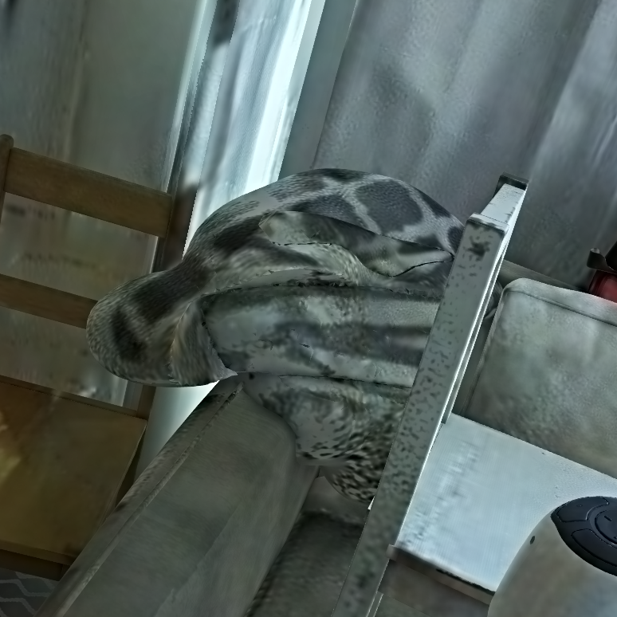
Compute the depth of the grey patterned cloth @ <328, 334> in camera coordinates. 889 mm.
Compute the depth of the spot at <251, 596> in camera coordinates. 949 mm.
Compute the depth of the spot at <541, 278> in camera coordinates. 1166 mm.
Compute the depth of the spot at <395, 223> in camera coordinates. 997 mm.
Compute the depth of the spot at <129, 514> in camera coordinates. 700 mm.
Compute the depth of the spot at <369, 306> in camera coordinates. 911 mm.
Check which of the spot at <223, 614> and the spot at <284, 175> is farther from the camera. The spot at <284, 175>.
